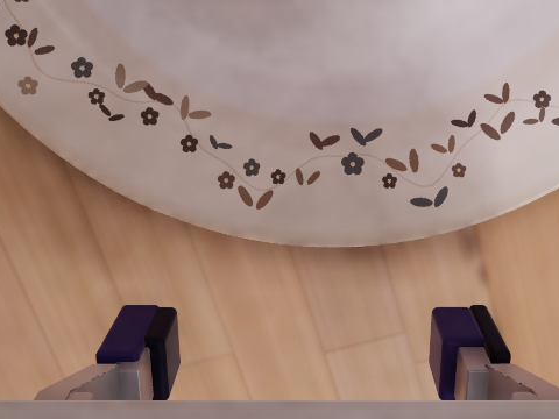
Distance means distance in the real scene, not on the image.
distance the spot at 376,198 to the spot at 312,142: 0.027 meters.
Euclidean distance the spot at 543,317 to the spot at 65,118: 0.182 meters.
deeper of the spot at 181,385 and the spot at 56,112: The spot at 181,385.
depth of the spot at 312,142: 0.228 meters.
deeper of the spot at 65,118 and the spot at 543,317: The spot at 543,317.
